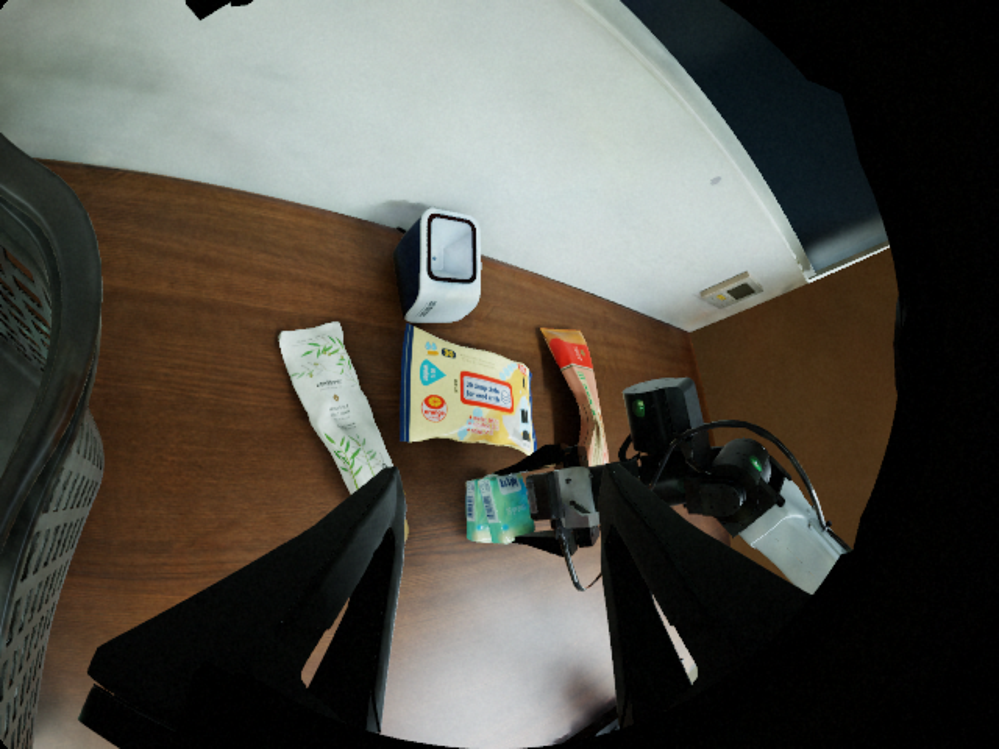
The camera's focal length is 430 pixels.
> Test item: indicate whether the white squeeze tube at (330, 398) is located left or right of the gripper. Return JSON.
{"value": "left"}
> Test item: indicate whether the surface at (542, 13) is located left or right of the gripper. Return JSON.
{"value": "right"}
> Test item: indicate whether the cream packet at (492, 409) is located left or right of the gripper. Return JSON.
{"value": "left"}
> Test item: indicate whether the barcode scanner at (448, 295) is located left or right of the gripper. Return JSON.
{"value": "left"}
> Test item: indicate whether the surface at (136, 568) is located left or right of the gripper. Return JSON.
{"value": "left"}
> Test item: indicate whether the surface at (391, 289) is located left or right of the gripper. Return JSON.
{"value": "left"}
